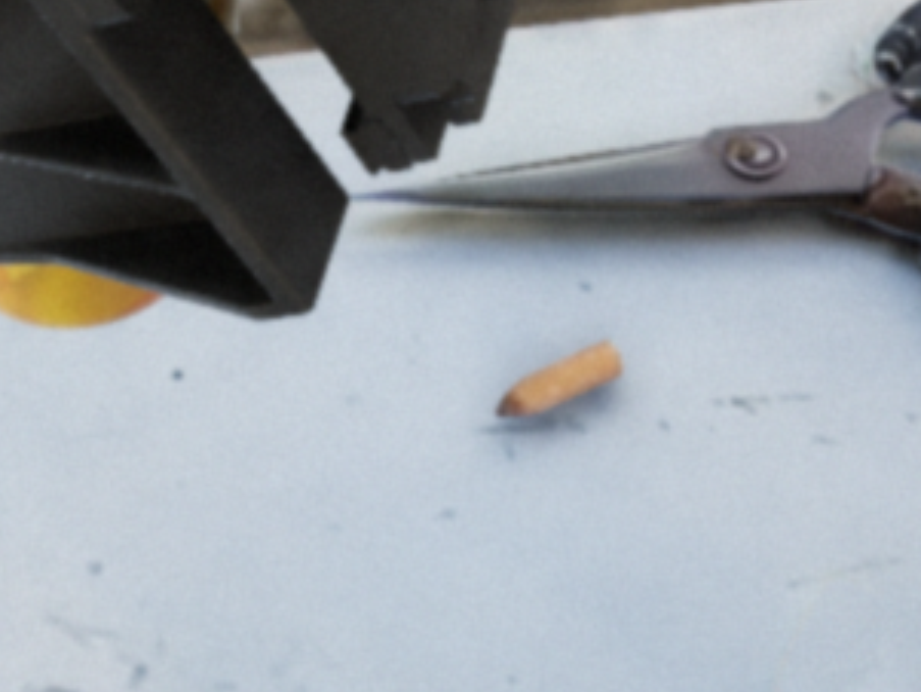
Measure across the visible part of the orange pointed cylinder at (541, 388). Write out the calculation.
True size: about 2.9 cm
Opposite edges: (495, 409), (620, 354)
Size in the image = sqrt((620 - 495)^2 + (409 - 354)^2) = 137 px
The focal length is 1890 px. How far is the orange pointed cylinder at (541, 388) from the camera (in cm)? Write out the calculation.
Depth = focal length * true size / size in the image = 1890 * 2.9 / 137 = 40.0 cm
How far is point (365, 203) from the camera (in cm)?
43.7
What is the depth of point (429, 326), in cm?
41.5
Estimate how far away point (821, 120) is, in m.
0.440
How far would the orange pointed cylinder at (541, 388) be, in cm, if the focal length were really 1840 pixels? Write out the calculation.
Depth = focal length * true size / size in the image = 1840 * 2.9 / 137 = 38.9 cm
